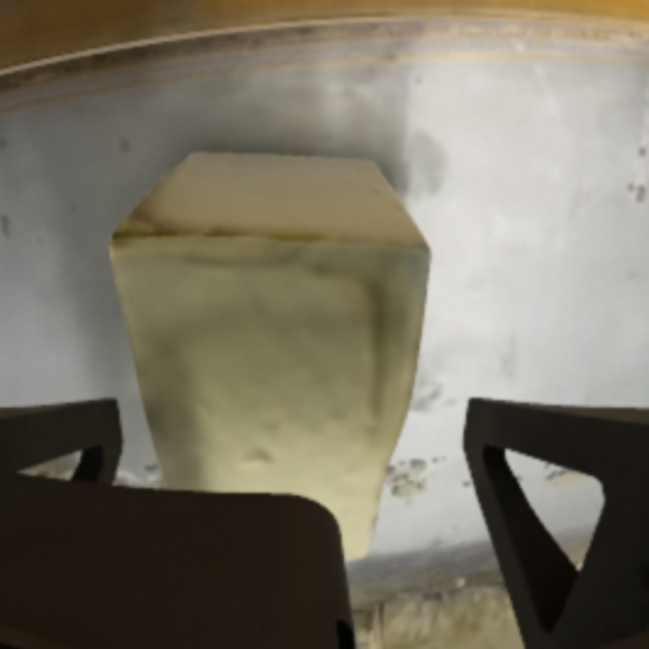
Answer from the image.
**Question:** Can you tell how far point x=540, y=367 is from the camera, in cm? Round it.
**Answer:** 19

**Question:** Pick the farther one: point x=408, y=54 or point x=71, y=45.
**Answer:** point x=408, y=54

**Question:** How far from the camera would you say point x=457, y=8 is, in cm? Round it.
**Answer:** 10

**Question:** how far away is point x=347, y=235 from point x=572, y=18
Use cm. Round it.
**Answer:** 8

